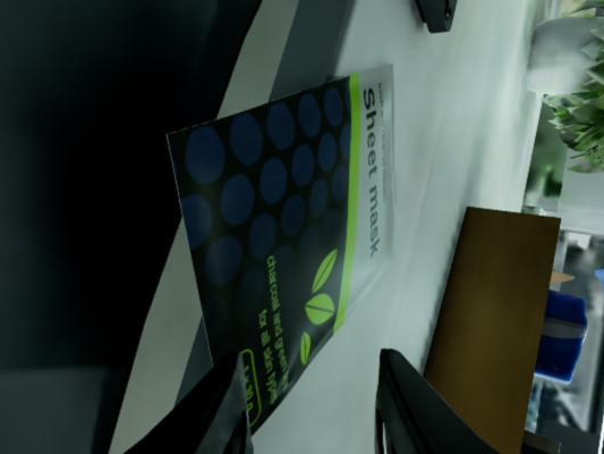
Need depth of the brown cardboard box at (475,334) from the camera. Use a full sentence.
Looking through the camera, the brown cardboard box at (475,334) is about 0.415 m away.
Find the distance between the spot at pixel (547,313) and the camera. Use a full sentence.
Looking through the camera, the spot at pixel (547,313) is about 0.470 m away.
How far does the camera sit from the spot at pixel (468,272)? Use a full sentence.
The spot at pixel (468,272) has a depth from the camera of 0.443 m.
Distance of the spot at pixel (466,72) from the lens? Use a full sentence.
The scene depth at the spot at pixel (466,72) is 0.378 m.
0.7 m: is the spot at pixel (465,326) farther than that from the camera? Reply YES or NO.
NO
Is the spot at pixel (400,383) more in the foreground than the spot at pixel (590,68)? Reply YES or NO.
YES
How far off is the spot at pixel (358,192) from whoever took this picture? Use a full sentence.
The distance from the camera to the spot at pixel (358,192) is 0.205 m.
